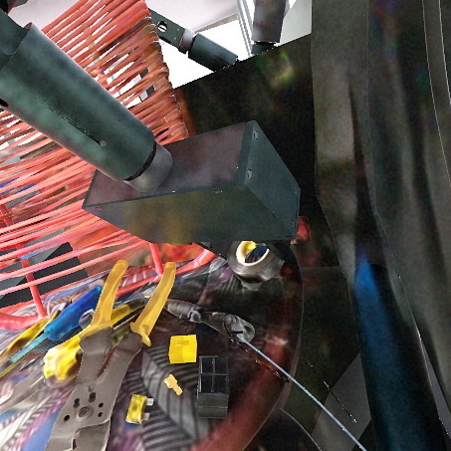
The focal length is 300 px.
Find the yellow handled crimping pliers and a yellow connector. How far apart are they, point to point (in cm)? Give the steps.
Yellow handled crimping pliers: pixel (95, 341), depth: about 27.2 cm
Yellow connector: pixel (184, 351), depth: about 25.1 cm
Difference in the image plane: about 8.4 cm
Depth difference = 27.2 - 25.1 = 2.1 cm
Total distance = sqrt(difference in the image plane^2 + depth difference^2) = sqrt(8.4^2 + 2.1^2) = 8.7 cm
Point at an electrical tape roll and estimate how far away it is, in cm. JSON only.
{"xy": [240, 268], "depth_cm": 30.9}
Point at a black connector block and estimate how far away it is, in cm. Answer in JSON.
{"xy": [211, 406], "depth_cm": 20.8}
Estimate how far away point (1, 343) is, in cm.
42.6
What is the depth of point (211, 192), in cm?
17.3
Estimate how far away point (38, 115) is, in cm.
14.0
